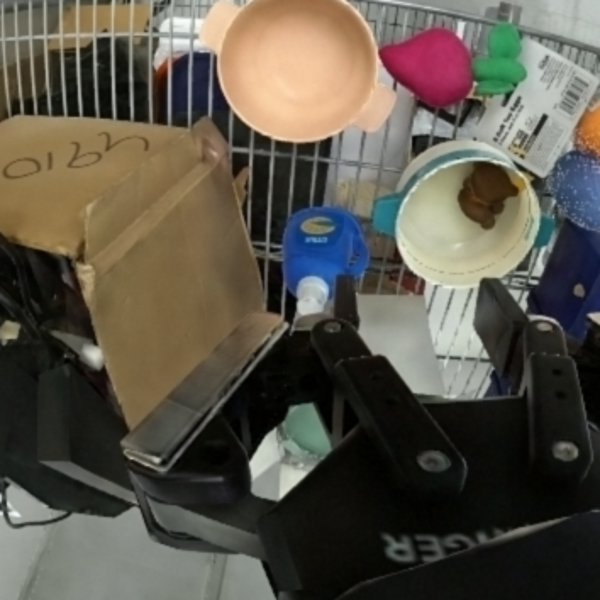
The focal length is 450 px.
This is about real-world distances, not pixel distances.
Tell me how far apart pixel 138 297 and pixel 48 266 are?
0.07 meters

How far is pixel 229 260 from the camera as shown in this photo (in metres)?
0.41

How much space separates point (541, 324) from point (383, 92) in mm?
239

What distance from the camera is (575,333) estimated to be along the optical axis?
31.8 cm

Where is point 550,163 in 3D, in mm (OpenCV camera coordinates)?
(212, -111, 329)

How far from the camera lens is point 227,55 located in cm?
30.6

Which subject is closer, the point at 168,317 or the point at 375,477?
the point at 375,477

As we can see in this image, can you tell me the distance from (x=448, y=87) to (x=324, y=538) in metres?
0.32

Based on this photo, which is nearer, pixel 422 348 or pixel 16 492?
pixel 422 348

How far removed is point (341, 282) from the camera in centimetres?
15.7

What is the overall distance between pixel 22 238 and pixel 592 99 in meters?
0.42

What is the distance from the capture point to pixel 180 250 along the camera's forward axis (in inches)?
12.80

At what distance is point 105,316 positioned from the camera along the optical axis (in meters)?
0.26

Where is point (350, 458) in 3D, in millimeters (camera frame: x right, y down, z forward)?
(9, 31, 84)

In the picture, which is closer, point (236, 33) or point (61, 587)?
point (236, 33)

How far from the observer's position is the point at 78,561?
2.998ft

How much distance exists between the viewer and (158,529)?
0.280ft
